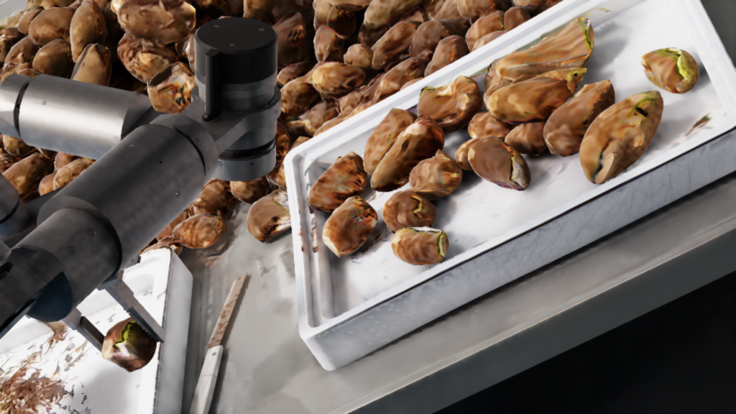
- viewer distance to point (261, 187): 1.69 meters
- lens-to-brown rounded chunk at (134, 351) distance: 1.43 meters
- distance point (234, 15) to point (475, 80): 0.36 meters
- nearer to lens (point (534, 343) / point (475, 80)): point (534, 343)
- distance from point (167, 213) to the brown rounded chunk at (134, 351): 0.40 meters
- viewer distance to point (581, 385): 2.35 meters
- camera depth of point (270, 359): 1.51 meters
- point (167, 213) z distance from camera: 1.06 meters
